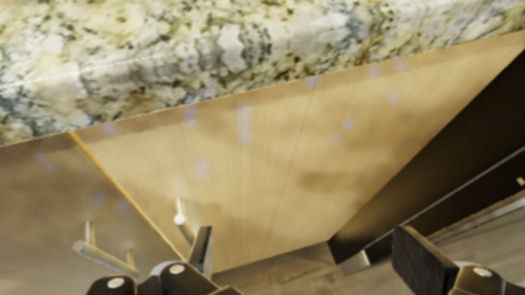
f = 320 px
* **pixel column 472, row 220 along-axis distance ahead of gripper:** 237 mm.
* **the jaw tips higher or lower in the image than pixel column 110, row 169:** Lower.
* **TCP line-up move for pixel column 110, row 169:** Left 139 mm / up 5 mm.
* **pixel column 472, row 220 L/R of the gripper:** Right.
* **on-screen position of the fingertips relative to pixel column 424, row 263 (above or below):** Above.
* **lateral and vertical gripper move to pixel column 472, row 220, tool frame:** Right 268 mm / down 96 mm.
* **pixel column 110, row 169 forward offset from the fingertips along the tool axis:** 104 mm.
